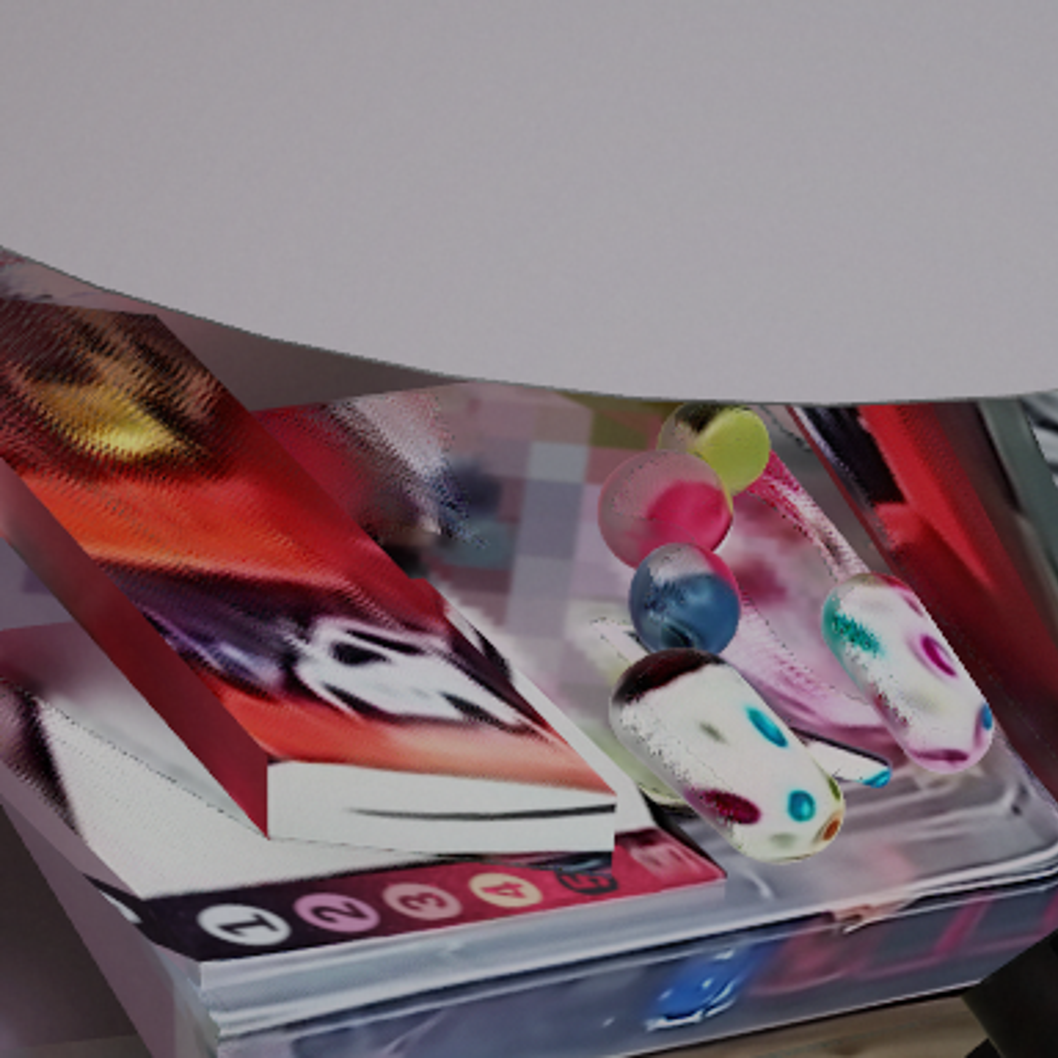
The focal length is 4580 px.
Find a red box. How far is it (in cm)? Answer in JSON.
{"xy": [196, 602], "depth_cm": 180.0}
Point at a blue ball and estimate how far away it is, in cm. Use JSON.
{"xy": [695, 602], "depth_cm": 185.1}
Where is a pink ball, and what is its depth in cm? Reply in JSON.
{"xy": [679, 480], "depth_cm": 189.6}
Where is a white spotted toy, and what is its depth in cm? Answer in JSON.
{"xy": [888, 615], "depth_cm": 185.8}
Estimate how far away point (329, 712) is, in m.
1.757
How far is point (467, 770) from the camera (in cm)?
173.8
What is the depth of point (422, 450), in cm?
197.6
